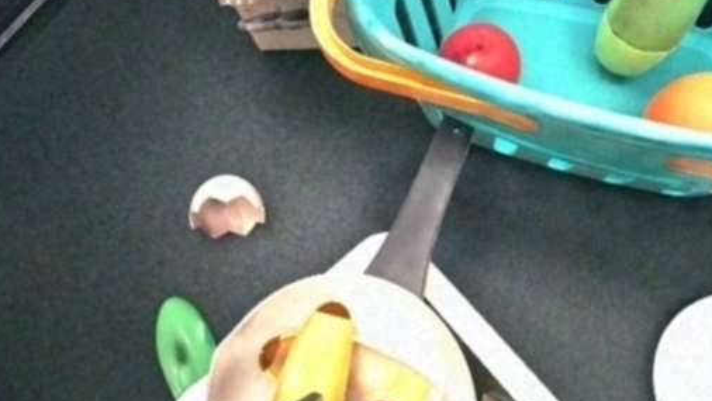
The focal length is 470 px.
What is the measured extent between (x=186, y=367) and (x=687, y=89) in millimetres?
305

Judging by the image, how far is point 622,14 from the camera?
25.0cm

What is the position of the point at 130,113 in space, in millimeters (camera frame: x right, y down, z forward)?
(-160, -62, 345)

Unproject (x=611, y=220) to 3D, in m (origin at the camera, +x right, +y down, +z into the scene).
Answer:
(0.150, 0.011, 0.265)

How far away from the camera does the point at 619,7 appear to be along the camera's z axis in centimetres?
25.1

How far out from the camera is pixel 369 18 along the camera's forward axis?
182 mm

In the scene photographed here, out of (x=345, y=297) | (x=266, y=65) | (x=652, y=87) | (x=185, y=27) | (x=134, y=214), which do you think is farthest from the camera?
(x=185, y=27)

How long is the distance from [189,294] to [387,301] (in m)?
0.134

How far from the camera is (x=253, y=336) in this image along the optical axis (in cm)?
22.9

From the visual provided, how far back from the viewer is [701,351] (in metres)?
0.234

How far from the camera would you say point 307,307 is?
0.236 metres

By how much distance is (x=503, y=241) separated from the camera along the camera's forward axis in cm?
27.2

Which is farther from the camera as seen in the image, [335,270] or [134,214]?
[134,214]

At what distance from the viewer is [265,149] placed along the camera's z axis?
12.50 inches

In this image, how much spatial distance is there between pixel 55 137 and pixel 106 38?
8.5 cm

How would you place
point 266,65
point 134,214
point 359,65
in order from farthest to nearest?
point 266,65 → point 134,214 → point 359,65

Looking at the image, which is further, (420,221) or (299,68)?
(299,68)

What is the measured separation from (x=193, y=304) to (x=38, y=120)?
19.0 cm

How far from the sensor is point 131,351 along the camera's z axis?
29.0 cm

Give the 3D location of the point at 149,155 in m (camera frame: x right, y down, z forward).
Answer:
(-0.140, -0.031, 0.331)

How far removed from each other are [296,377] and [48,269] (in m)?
0.208

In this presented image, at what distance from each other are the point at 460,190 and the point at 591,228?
7.9 centimetres
